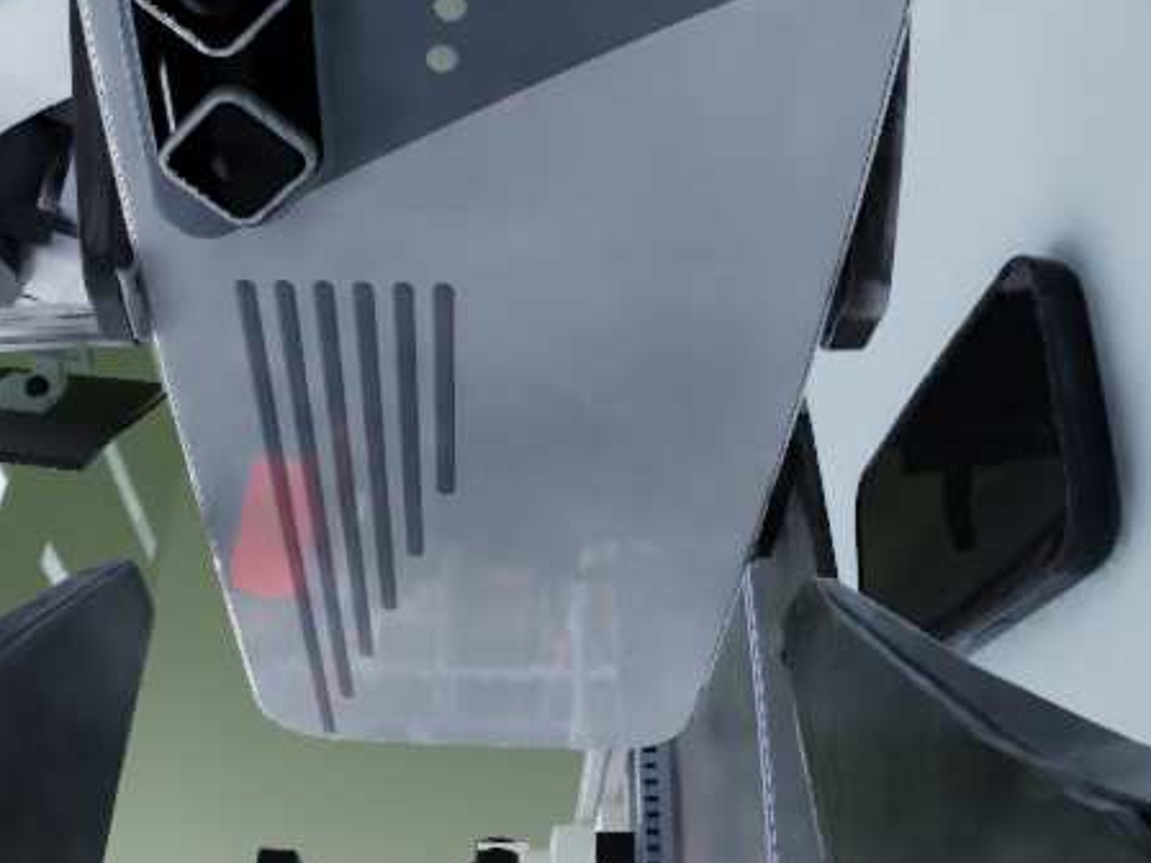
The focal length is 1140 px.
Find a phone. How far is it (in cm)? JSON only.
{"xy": [420, 217], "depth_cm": 10.4}
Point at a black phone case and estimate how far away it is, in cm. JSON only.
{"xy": [1098, 494], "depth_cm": 20.6}
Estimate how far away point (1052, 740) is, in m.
0.089
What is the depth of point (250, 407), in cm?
12.5
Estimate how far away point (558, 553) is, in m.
0.144
